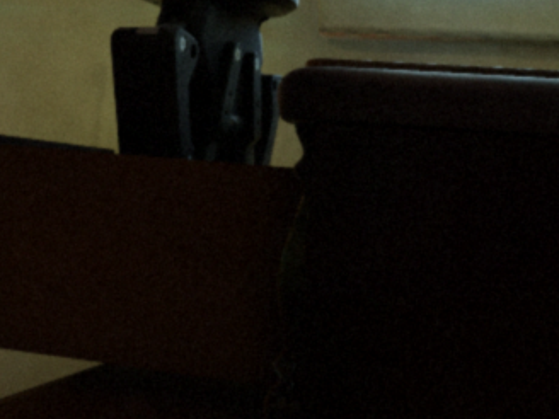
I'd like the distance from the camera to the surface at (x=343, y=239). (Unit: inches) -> 10.6 inches
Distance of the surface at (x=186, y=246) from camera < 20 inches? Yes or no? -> yes
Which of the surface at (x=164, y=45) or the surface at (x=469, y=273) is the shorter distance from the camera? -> the surface at (x=469, y=273)
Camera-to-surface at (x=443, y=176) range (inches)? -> 10.3 inches
